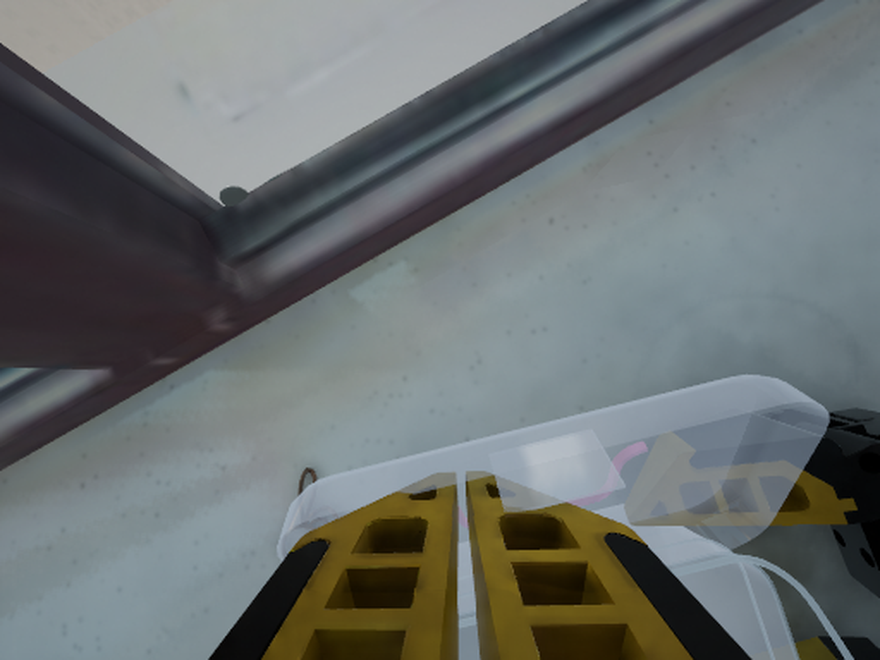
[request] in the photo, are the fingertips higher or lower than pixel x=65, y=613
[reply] higher
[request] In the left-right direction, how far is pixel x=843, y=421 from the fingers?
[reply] right by 0.134 meters
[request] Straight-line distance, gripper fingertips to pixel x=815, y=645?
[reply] about 0.179 meters
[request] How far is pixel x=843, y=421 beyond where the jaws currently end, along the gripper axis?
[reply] about 0.041 meters
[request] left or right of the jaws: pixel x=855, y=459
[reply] right
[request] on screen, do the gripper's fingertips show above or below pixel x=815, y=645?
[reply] above
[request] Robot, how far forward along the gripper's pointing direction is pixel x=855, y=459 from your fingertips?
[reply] about 0.018 meters
